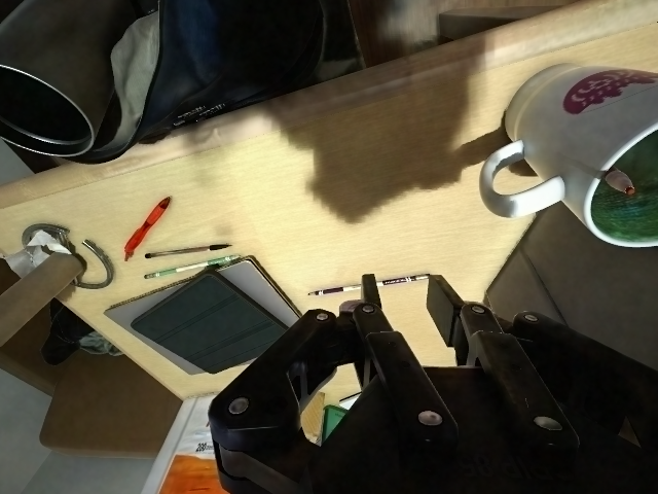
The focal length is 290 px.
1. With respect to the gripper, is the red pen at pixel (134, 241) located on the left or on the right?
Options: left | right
left
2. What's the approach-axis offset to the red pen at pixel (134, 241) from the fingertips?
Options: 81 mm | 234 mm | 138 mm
234 mm
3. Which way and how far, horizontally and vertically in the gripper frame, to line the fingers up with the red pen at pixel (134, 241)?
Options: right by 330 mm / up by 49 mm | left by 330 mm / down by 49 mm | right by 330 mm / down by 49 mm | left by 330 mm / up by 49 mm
left by 330 mm / down by 49 mm
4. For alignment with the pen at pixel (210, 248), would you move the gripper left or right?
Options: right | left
left
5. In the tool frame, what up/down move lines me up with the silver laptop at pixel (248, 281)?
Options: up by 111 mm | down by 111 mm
down by 111 mm
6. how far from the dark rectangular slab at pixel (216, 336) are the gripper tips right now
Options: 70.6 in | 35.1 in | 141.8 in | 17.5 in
17.5 in
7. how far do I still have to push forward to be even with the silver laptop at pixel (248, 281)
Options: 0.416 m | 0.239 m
0.239 m
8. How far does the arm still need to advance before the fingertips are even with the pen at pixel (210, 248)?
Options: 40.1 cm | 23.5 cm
23.5 cm
